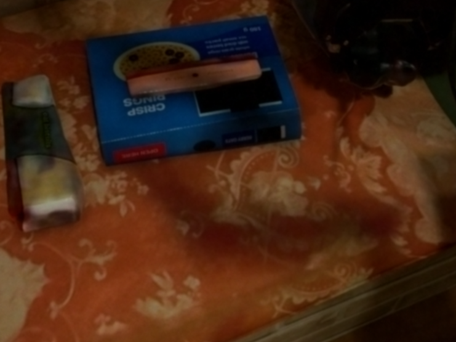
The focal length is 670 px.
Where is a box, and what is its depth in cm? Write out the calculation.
Pixel: (218, 126)
Edges: (94, 103), (288, 76)
Apparent size = √((288 - 94)² + (103 - 76)²) = 196 px
Physical size ≈ 19.4 cm
Depth = focal length × physical size / apparent size = 670 × 19.4 / 196 = 66.3 cm
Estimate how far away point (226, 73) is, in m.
0.660
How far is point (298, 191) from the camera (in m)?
0.636
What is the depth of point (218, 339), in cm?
58.2
